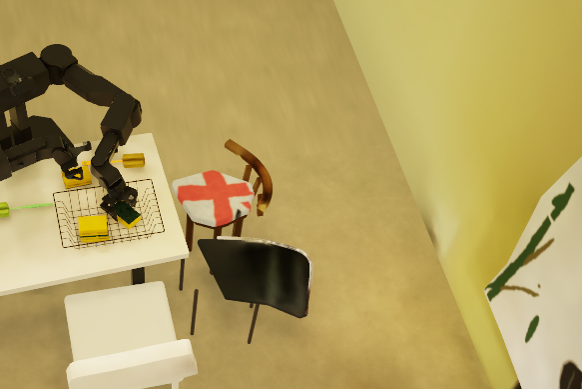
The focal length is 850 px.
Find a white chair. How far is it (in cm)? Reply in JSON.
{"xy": [123, 330], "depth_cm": 332.2}
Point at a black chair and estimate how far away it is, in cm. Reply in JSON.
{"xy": [276, 278], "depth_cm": 358.4}
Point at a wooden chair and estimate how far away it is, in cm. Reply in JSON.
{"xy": [253, 160], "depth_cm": 367.0}
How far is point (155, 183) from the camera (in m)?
3.352
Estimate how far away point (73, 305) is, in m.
3.352
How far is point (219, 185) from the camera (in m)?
3.696
